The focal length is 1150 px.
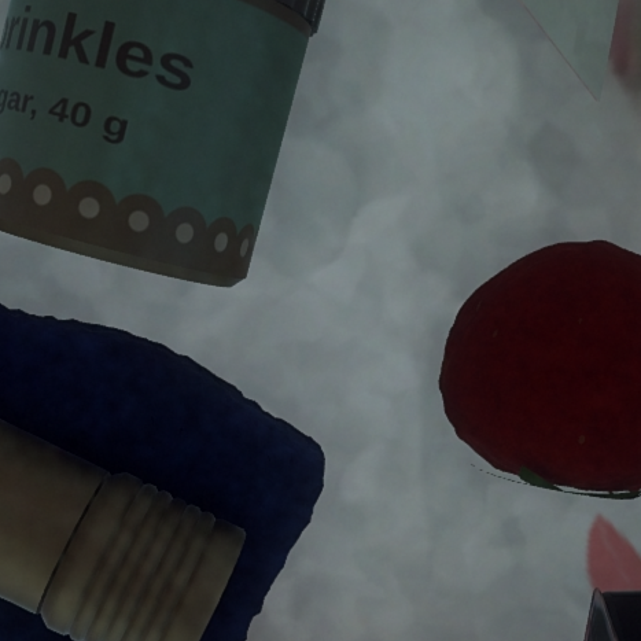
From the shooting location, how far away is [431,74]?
21.3 centimetres

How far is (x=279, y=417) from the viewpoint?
215mm

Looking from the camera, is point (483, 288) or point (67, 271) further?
point (67, 271)

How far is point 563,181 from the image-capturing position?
8.45 inches

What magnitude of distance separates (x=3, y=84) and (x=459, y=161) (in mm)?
84

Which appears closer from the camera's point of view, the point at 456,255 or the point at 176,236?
the point at 176,236

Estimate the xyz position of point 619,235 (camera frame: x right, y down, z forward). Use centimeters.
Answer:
(5.5, -1.6, 21.5)

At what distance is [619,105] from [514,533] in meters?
0.082

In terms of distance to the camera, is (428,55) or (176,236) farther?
(428,55)

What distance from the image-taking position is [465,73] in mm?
213

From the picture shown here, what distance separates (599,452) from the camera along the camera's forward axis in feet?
0.568

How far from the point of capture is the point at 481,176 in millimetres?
214

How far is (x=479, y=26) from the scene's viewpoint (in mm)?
213

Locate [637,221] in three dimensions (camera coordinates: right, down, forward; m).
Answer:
(0.059, -0.018, 0.215)

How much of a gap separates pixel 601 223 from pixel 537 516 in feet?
0.185

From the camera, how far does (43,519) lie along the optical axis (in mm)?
171

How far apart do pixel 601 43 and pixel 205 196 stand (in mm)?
70
